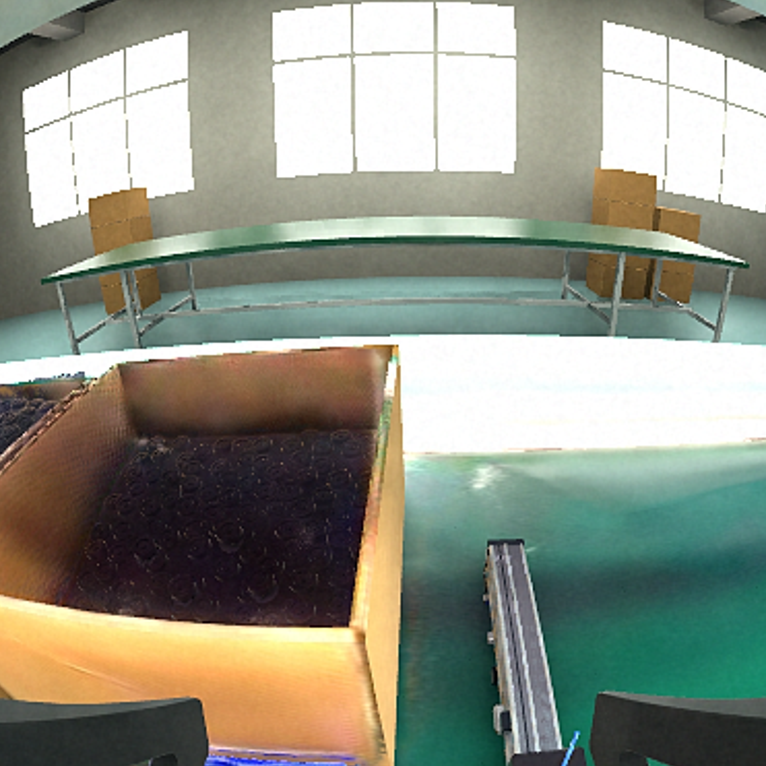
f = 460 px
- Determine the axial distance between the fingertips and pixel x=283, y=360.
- 34.0 centimeters
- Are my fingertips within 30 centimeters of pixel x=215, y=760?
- yes
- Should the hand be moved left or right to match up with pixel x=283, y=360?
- left
